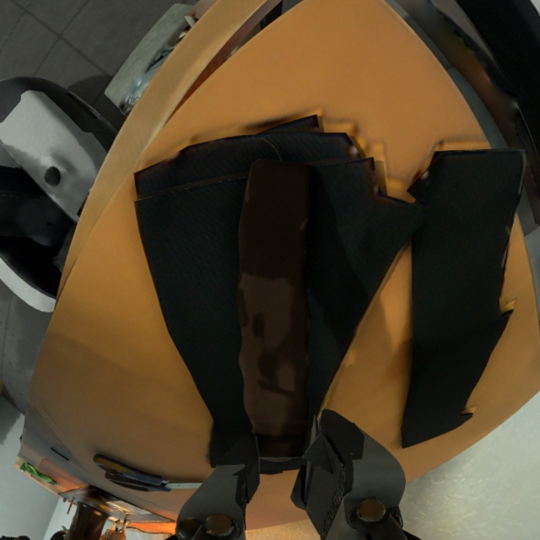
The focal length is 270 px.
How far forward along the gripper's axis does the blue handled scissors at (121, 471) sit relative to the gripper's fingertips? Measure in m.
In the pointing direction, the distance still to close between the jaws and the blue handled scissors at (121, 471) is 0.072 m.
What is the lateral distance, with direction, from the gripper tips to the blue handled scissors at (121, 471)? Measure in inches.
Relative to the jaws, the side-to-side position of the blue handled scissors at (121, 471) is 6.5 in left.
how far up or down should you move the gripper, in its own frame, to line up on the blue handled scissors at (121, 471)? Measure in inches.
In the end effector's frame, the vertical correction needed to align with the blue handled scissors at (121, 471) is 6.4 in down.
